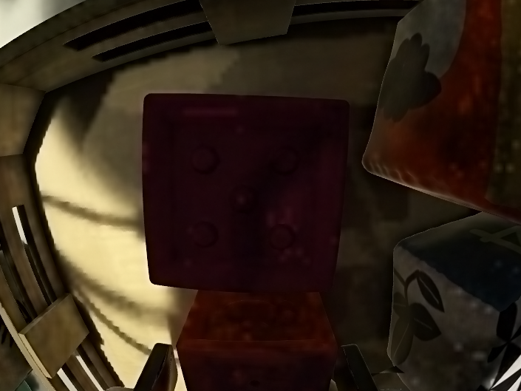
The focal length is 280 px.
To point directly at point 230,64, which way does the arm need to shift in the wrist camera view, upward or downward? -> Up.
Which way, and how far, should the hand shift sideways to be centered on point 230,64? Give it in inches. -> Left by 0.5 inches.
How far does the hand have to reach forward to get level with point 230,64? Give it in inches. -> 1.2 inches.
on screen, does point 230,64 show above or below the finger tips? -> Above.
